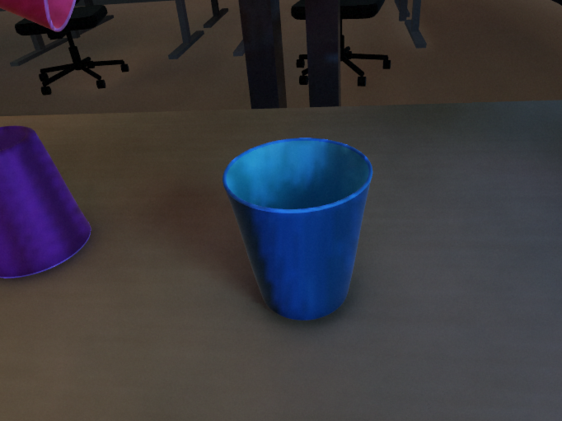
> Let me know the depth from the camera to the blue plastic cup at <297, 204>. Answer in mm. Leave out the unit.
285
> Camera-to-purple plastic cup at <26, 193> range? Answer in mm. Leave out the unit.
296
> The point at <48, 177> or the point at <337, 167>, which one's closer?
point at <337, 167>
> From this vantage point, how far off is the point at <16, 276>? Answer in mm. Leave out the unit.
312
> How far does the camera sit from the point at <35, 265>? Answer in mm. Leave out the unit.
312
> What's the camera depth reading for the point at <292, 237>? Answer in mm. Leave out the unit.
217
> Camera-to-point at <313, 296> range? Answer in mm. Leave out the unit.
246
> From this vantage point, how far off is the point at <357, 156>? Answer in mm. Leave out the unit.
250
